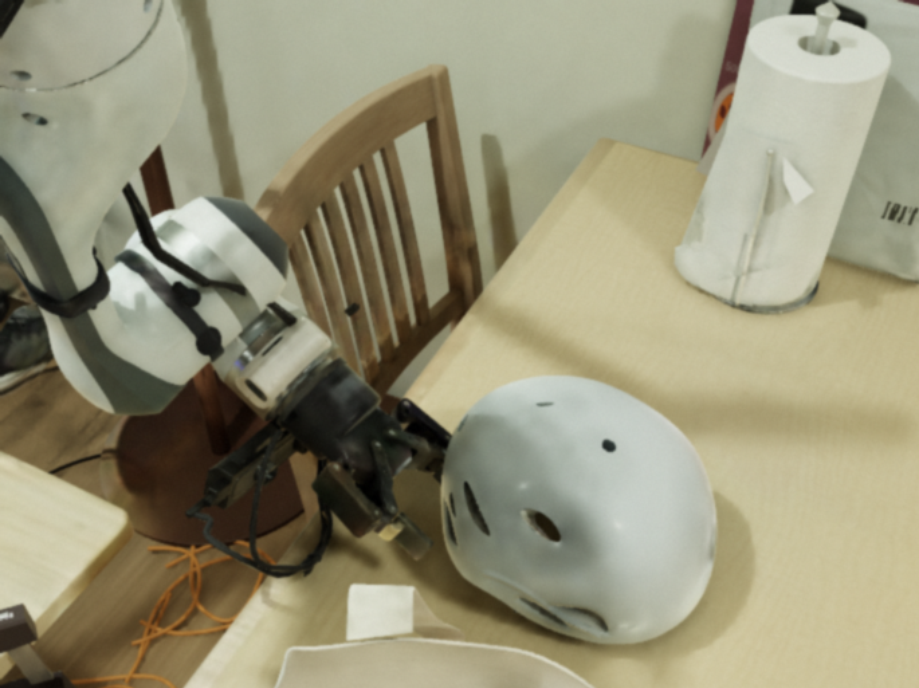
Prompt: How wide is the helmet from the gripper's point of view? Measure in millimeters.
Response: 239

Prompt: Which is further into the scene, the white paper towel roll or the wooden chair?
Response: wooden chair

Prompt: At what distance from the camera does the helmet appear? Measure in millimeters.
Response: 775

